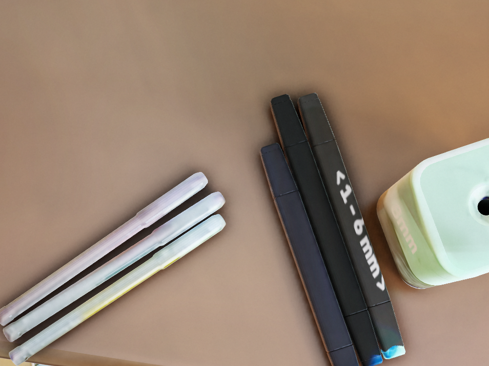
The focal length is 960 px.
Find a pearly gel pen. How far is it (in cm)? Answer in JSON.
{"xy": [181, 224], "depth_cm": 55.1}
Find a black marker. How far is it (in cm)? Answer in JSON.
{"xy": [318, 202], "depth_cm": 54.7}
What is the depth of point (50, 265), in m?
0.559
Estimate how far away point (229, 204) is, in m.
0.563
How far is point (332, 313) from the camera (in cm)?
53.6
